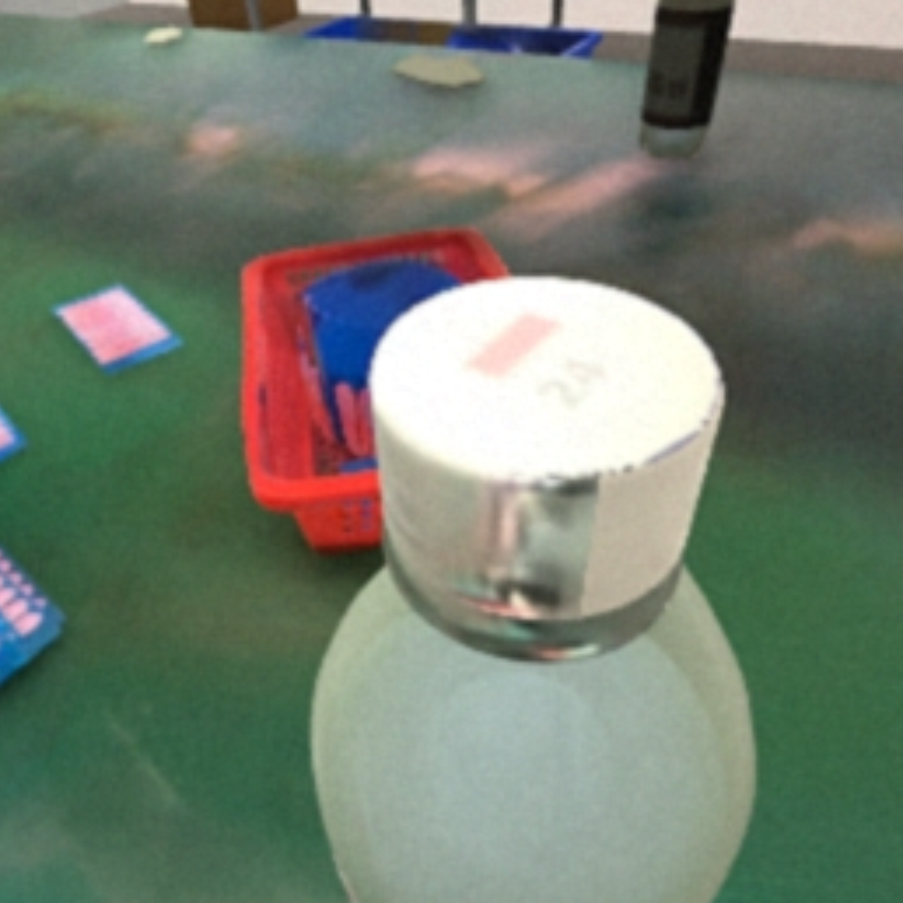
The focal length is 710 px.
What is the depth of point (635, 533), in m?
0.058
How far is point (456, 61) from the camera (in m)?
0.939
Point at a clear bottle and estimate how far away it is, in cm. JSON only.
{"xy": [558, 869], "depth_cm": 7.6}
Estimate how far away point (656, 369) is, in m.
0.062
